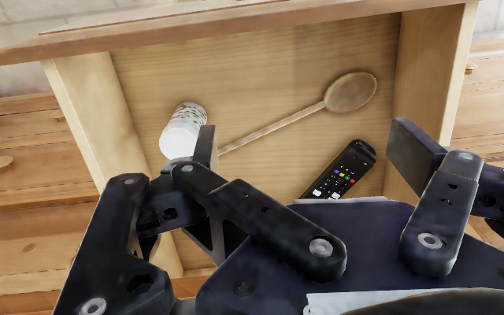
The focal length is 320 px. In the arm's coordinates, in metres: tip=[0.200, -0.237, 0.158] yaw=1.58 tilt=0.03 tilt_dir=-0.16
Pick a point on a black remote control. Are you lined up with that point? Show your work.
Black remote control: at (362, 155)
Where the gripper would land: (269, 40)
Error right in the image ~ 0.118 m
Error up in the image ~ -0.138 m
Image right, in the arm's axes = (cos(yaw), sin(yaw)) = (cos(1.58), sin(1.58)) = (-0.009, 1.000)
Image up, in the arm's axes = (-sin(yaw), cos(yaw)) = (-1.000, -0.009)
Move = error right * image right + error up * image up = 0.118 * (-0.009, 1.000) + (-0.138) * (-1.000, -0.009) = (0.137, 0.119) m
Target = tip + move = (0.200, -0.237) + (0.137, 0.119) = (0.337, -0.118) m
Distance to move = sqrt(0.137**2 + 0.119**2) = 0.181 m
Lined up (within 0.02 m)? 0.181 >= 0.02, so no
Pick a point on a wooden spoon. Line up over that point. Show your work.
Wooden spoon: at (350, 90)
Where the gripper would land: (269, 40)
Error right in the image ~ 0.097 m
Error up in the image ~ -0.058 m
Image right, in the arm's axes = (cos(yaw), sin(yaw)) = (cos(1.58), sin(1.58)) = (-0.009, 1.000)
Image up, in the arm's axes = (-sin(yaw), cos(yaw)) = (-1.000, -0.009)
Move = error right * image right + error up * image up = 0.097 * (-0.009, 1.000) + (-0.058) * (-1.000, -0.009) = (0.057, 0.098) m
Target = tip + move = (0.200, -0.237) + (0.057, 0.098) = (0.257, -0.139) m
Distance to move = sqrt(0.057**2 + 0.098**2) = 0.113 m
Lined up to begin with (within 0.02 m)? 0.113 >= 0.02, so no
